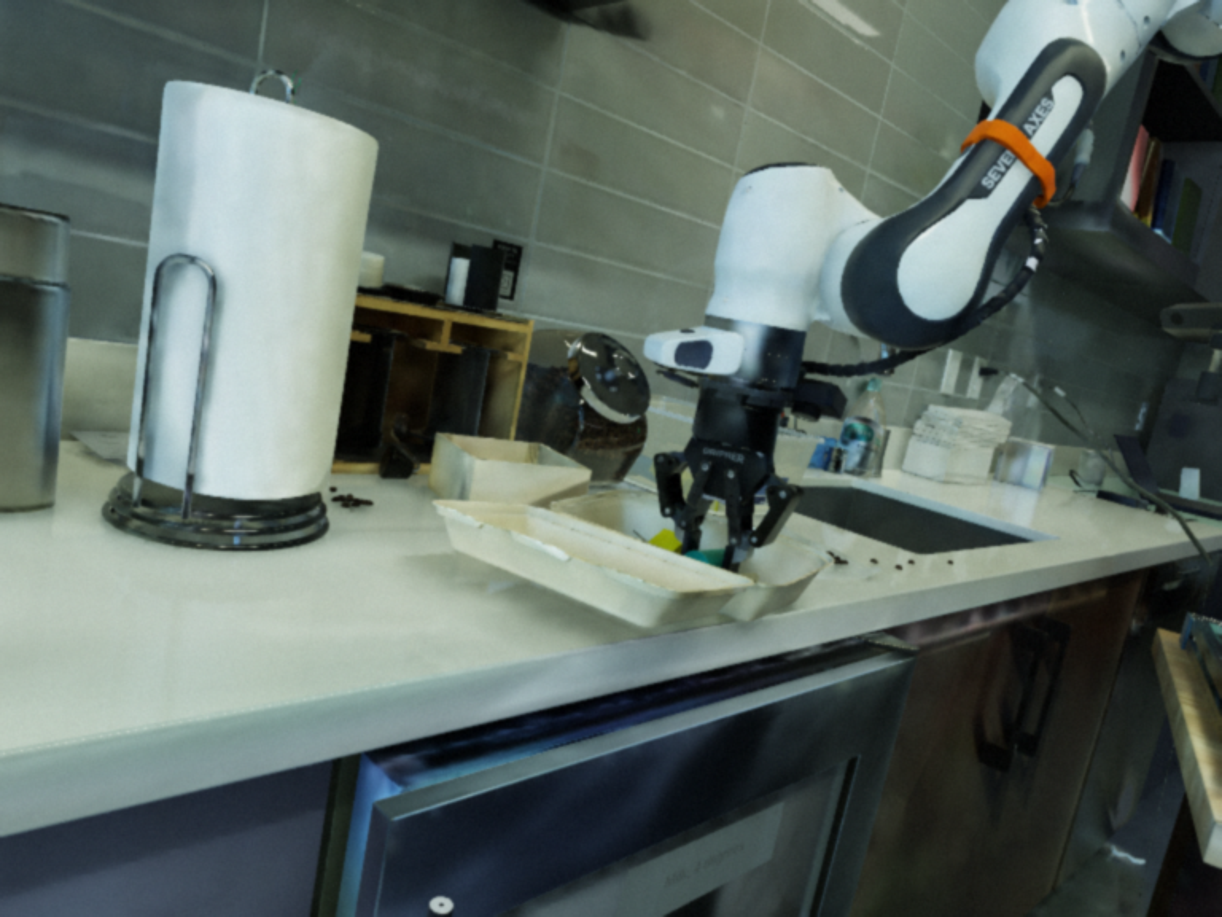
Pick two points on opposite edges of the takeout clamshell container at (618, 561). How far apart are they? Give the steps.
Physical size ~ 28.5 cm
Opposite edges: (462, 501), (788, 604)
Size in the image = sqrt((788 - 462)**2 + (604 - 501)**2) = 342 px
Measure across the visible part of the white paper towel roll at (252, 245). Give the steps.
Physical size ~ 27.9 cm
Opposite edges: (217, 496), (273, 100)
Size in the image = sqrt((273 - 217)**2 + (496 - 100)**2) = 400 px
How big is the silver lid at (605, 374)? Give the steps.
Physical size ~ 12.7 cm
Opposite edges: (573, 342), (644, 413)
Size in the image = sqrt((644 - 573)**2 + (413 - 342)**2) = 100 px
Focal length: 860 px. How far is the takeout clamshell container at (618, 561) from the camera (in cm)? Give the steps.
Distance = focal length * physical size / size in the image = 860 * 28.5 / 342 = 71.7 cm
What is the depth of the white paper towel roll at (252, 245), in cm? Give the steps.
Distance = focal length * physical size / size in the image = 860 * 27.9 / 400 = 60.0 cm
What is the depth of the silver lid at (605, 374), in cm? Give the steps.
Distance = focal length * physical size / size in the image = 860 * 12.7 / 100 = 109.2 cm
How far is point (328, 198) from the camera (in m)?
0.621
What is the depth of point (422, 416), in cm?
112.2
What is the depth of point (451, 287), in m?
1.046
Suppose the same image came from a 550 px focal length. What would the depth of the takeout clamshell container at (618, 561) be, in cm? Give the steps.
Distance = focal length * physical size / size in the image = 550 * 28.5 / 342 = 45.8 cm
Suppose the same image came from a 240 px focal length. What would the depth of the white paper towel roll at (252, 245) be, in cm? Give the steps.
Distance = focal length * physical size / size in the image = 240 * 27.9 / 400 = 16.7 cm
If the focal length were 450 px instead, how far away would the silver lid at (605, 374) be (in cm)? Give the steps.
Distance = focal length * physical size / size in the image = 450 * 12.7 / 100 = 57.1 cm
